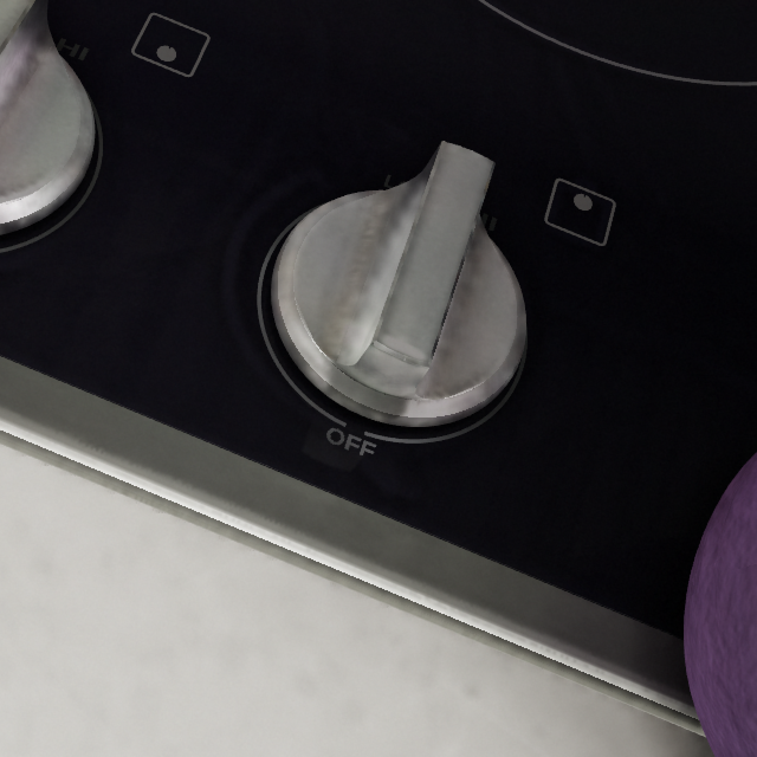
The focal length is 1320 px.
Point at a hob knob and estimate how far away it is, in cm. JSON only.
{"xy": [377, 266], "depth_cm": 20.4}
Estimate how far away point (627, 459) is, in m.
0.209
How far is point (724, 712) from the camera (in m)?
0.162
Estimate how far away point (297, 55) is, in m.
0.232
